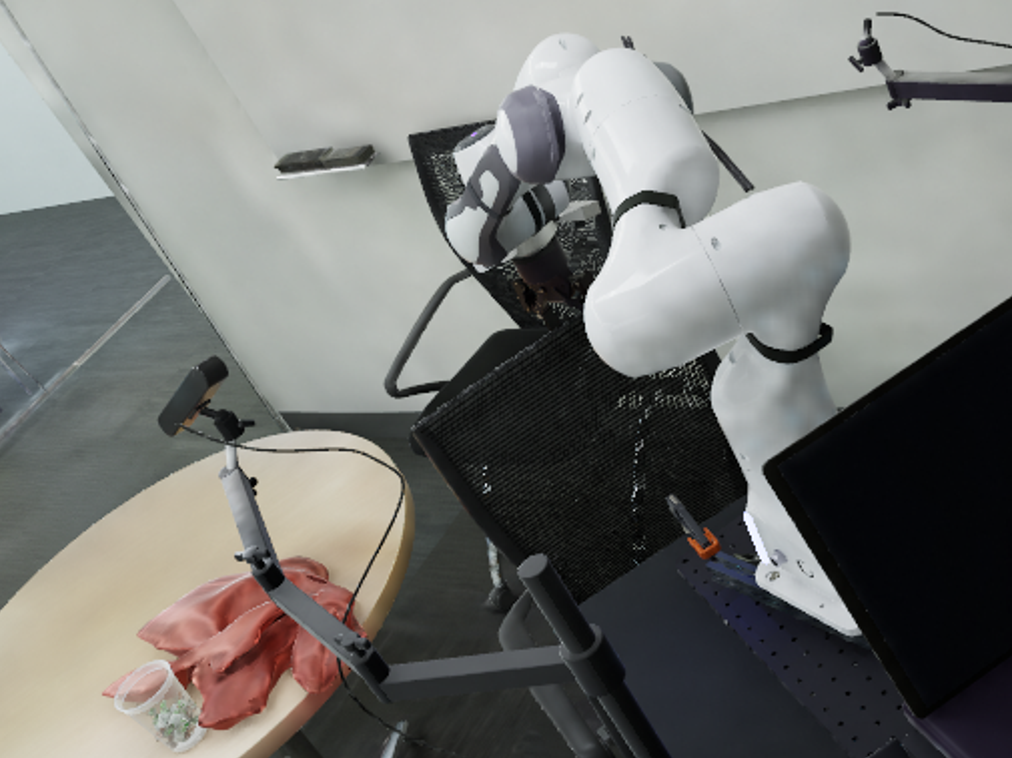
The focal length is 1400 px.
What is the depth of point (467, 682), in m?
1.247
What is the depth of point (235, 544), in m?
2.426
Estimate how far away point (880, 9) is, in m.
2.277
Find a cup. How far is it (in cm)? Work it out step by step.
Position in the image: (155, 710)
Edges: (130, 674), (198, 741)
Size in the image = √((198 - 130)² + (741 - 674)²) = 95 px
Physical size ≈ 13.9 cm
Depth = focal length · physical size / size in the image = 1400 · 13.9 / 95 = 204.8 cm
